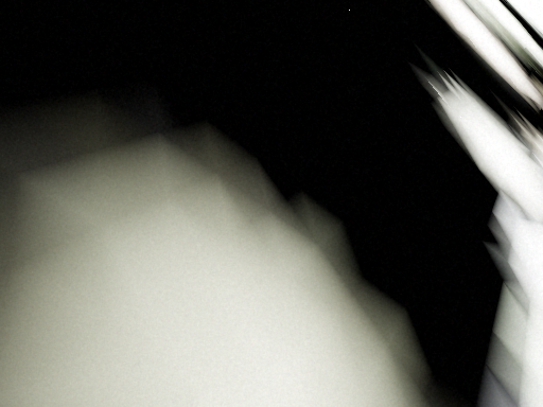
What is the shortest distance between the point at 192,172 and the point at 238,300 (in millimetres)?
38

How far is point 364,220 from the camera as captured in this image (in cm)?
18.2

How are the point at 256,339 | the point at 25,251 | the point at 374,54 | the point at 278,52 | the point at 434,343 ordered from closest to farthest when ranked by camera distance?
the point at 25,251 → the point at 256,339 → the point at 434,343 → the point at 278,52 → the point at 374,54

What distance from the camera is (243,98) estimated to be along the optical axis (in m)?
0.18

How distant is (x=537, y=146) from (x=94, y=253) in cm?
47.3

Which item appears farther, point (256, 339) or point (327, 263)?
point (327, 263)

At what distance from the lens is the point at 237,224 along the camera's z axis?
0.446 feet

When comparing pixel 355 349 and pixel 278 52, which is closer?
pixel 355 349

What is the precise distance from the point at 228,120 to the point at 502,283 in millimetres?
147

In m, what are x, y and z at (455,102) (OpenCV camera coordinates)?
(0.134, -0.074, 0.375)

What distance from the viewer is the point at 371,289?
0.521ft

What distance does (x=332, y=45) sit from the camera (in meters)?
0.27

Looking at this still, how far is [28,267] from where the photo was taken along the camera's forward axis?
0.09 meters

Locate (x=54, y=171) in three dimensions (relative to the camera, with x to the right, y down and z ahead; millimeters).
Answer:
(-46, -7, 108)

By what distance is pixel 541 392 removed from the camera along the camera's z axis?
19.1cm

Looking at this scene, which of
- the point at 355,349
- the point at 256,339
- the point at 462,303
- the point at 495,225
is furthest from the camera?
the point at 495,225

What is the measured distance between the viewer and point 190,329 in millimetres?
107

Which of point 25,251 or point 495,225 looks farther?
point 495,225

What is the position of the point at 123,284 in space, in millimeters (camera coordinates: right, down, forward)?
(-29, 16, 103)

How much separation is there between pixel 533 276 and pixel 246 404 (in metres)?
0.21

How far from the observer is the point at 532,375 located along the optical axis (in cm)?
19.5

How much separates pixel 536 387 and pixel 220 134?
148 mm
